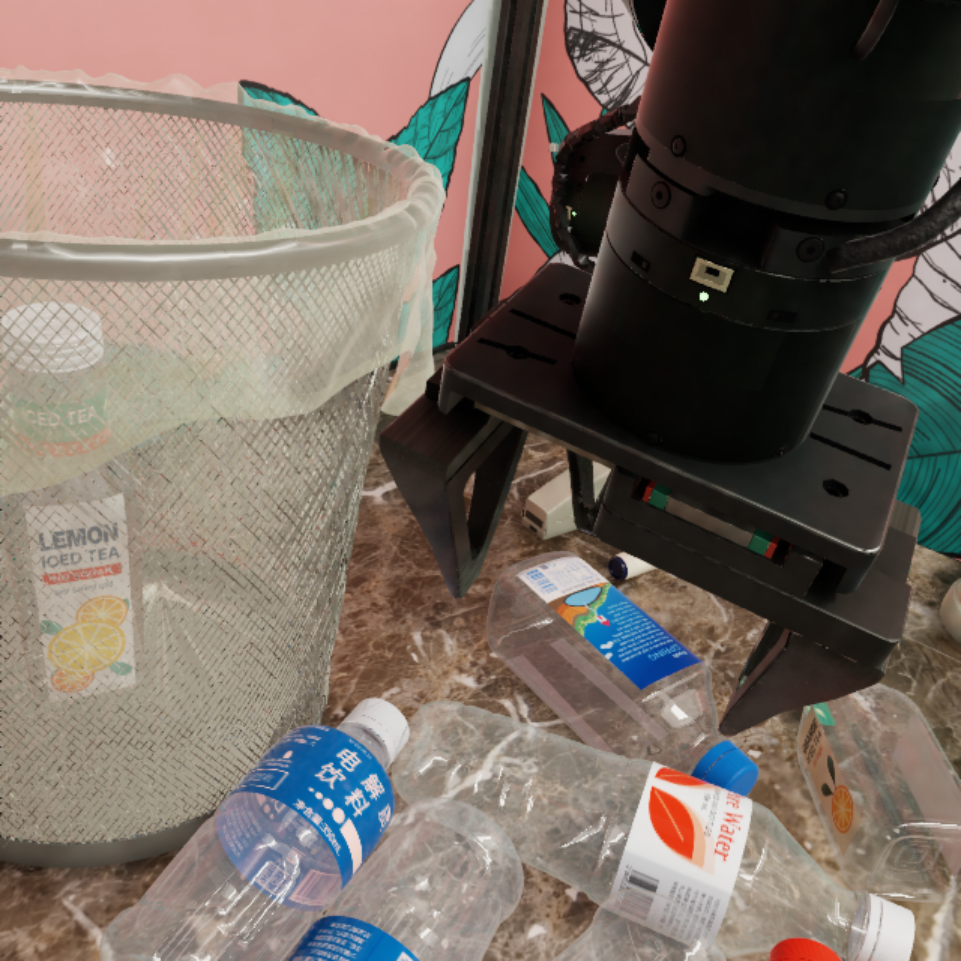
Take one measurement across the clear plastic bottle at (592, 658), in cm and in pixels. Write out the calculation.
Actual size ≈ 14.8 cm
Endpoints: (498, 578), (705, 754)
Apparent size = √((705 − 498)² + (754 − 578)²) = 272 px
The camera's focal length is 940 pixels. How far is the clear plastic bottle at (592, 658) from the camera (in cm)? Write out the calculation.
Depth = focal length × actual size / apparent size = 940 × 14.8 / 272 = 51.1 cm
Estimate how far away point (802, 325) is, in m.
0.177
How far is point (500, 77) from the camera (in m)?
0.911
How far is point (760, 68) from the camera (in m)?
0.150
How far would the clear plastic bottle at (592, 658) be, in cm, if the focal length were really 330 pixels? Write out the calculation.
Depth = focal length × actual size / apparent size = 330 × 14.8 / 272 = 18.0 cm
